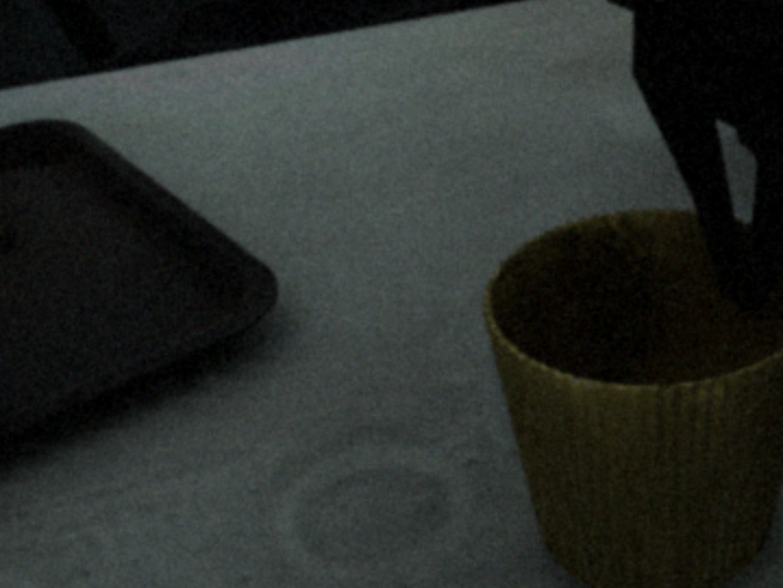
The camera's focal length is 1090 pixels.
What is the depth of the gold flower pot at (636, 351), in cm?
34.7
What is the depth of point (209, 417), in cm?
43.7
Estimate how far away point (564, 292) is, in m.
0.357
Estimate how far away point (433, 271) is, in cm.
51.5
